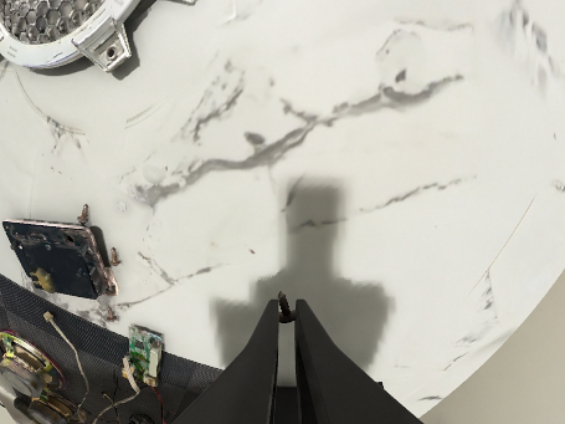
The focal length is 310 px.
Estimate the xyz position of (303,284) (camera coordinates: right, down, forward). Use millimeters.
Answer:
(12, 40, 169)

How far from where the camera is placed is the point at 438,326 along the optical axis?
0.193m

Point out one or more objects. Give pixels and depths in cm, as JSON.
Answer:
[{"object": "round speaker driver", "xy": [21, 372], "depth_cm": 18.0}, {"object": "brown screw", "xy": [282, 299], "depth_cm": 10.2}, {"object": "black rectangular panel", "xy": [52, 250], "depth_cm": 14.4}, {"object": "beige cable", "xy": [49, 320], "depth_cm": 17.1}, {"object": "green circuit board", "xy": [139, 342], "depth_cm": 18.2}]

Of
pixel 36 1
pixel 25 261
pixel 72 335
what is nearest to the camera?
pixel 36 1

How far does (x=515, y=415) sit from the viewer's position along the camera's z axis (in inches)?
25.71

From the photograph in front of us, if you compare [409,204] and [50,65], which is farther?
[409,204]

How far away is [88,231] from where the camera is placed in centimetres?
13.8

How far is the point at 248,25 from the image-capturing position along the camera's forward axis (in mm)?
111

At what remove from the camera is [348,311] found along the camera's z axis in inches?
7.08

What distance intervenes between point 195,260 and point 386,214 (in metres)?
0.104

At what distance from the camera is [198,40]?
112 millimetres

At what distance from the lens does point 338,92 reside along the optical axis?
0.408 ft

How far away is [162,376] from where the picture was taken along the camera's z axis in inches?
8.21

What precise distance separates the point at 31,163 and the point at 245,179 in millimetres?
124

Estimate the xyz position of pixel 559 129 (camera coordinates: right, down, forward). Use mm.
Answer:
(172, -50, 130)

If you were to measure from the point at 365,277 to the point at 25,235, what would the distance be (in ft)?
0.676

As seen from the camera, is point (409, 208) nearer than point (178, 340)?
Yes

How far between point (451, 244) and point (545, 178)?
8.1cm
